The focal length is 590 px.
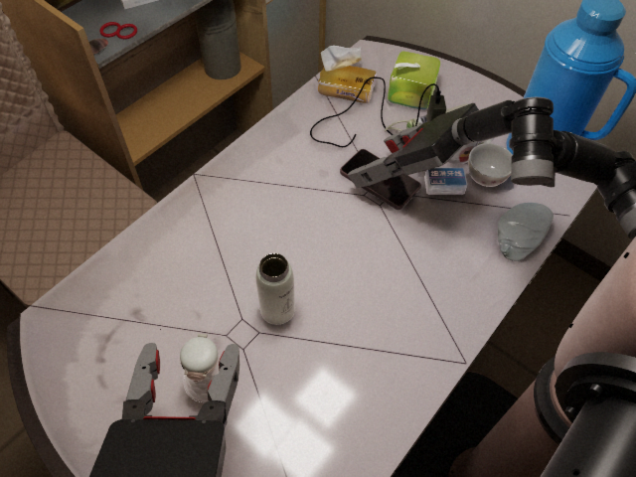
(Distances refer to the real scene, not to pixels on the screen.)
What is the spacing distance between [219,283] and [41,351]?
339mm

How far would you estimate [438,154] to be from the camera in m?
1.01

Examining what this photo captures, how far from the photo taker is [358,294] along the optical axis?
1.14 metres

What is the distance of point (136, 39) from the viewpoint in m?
1.48

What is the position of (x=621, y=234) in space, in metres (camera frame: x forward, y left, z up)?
(1.843, -0.948, 0.014)

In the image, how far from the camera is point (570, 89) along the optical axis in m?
1.12

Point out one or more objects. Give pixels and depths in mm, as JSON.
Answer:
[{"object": "plastic box", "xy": [443, 179], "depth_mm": 1264}, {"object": "large blue vacuum flask", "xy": [569, 65], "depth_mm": 1089}, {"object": "white printed bowl", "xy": [489, 163], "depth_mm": 1317}, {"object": "insulated bottle", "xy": [279, 278], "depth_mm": 977}]

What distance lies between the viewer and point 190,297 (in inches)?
44.55

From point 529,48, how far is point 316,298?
100.9cm

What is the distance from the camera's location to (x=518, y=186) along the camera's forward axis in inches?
51.07

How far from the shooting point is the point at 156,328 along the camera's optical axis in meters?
1.09

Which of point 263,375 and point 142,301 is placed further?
point 142,301

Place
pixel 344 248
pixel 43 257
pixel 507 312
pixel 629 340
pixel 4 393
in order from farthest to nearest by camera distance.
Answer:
pixel 4 393 > pixel 43 257 > pixel 344 248 > pixel 507 312 > pixel 629 340

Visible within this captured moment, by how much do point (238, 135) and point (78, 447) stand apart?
1600mm

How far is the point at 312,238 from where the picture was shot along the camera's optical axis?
47.69 inches

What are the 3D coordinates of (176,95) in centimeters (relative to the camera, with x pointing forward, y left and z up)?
(189.2, 45.4, 45.7)

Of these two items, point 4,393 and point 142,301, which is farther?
point 4,393

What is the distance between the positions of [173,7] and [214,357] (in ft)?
3.36
